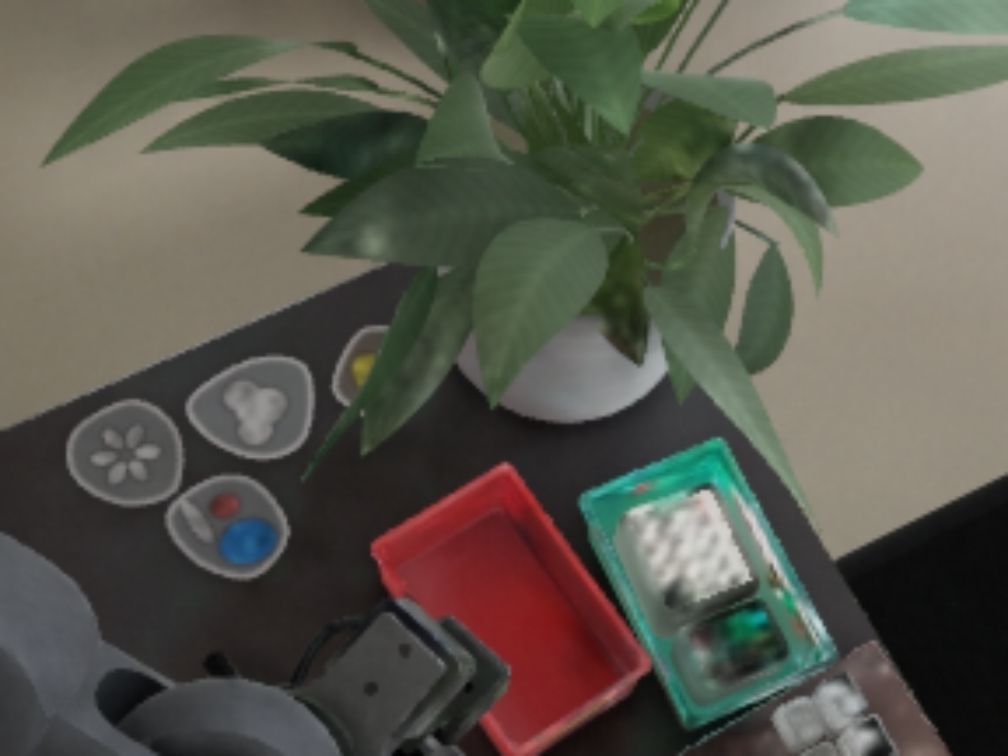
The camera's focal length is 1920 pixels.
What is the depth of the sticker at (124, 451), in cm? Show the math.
Real size ~ 6.5 cm
Opposite edges: (67, 451), (181, 451)
Size in the image = 181 - 67 = 114 px
Distance from the camera = focal length * real size / size in the image = 1920 * 6.5 / 114 = 109.5 cm
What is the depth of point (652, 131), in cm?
96.1
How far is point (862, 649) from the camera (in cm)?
107.8
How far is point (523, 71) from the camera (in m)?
0.782
